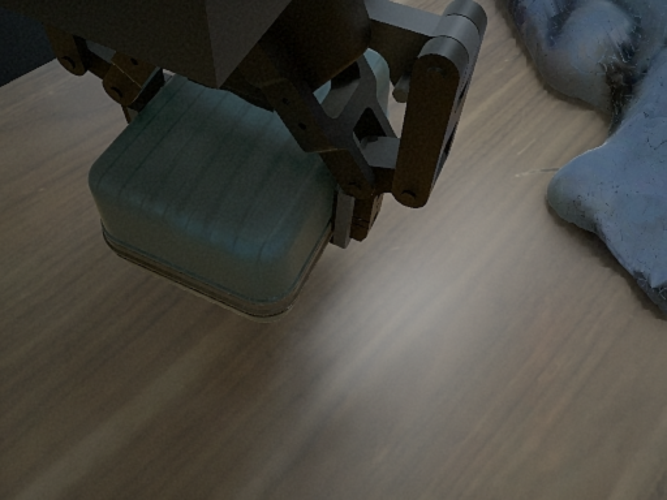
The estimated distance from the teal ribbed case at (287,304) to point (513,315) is 13 cm.
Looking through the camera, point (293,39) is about 15 cm away.
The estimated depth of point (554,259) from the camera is 30 cm.
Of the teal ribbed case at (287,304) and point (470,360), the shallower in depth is the teal ribbed case at (287,304).
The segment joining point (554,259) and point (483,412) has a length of 9 cm.
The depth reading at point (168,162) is 19 cm.
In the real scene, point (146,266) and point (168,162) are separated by 4 cm, point to point.
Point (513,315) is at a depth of 28 cm.
